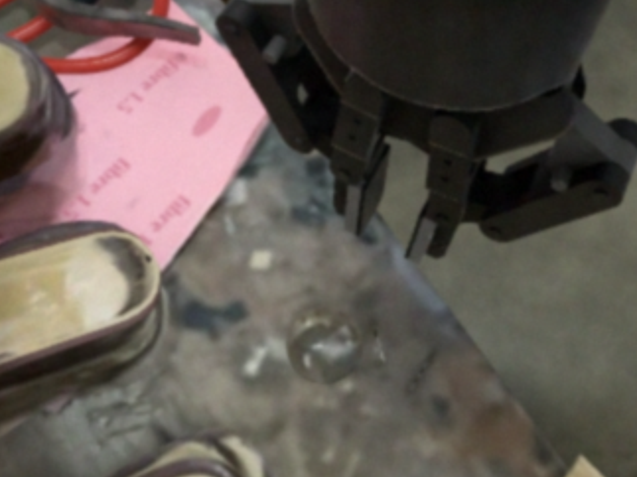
- deeper of point (103, 278) and point (109, 190): Point (109, 190)
- point (290, 351) distance from viewpoint: 42.4 cm
- Distance (point (290, 351), point (109, 190)): 12.8 cm
- front-most of point (73, 312), point (0, 213): Point (73, 312)
- camera-to-point (123, 280) distance: 39.1 cm
- depth of point (318, 377): 41.9 cm
- range point (123, 280) to point (73, 312): 2.5 cm
